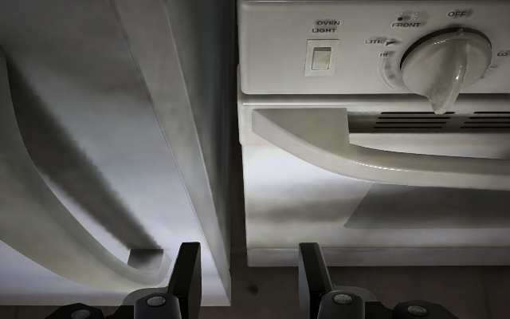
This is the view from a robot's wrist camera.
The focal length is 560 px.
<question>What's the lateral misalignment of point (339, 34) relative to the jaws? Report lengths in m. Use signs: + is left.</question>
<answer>-0.047</answer>
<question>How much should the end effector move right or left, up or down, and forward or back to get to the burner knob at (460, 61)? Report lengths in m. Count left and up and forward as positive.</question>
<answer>(-0.108, 0.056, 0.119)</answer>
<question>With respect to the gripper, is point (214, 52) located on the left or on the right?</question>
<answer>left</answer>
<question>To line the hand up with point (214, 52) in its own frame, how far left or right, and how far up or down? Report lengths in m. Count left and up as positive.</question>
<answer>(0.042, 0.029)</answer>
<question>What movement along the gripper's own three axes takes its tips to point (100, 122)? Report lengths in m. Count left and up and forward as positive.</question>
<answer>(0.058, 0.043, 0.037)</answer>
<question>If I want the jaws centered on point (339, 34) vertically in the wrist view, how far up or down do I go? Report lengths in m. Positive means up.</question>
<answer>0.069</answer>
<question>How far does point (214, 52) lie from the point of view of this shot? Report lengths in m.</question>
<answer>0.605</answer>
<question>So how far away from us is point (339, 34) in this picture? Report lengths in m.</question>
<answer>0.306</answer>
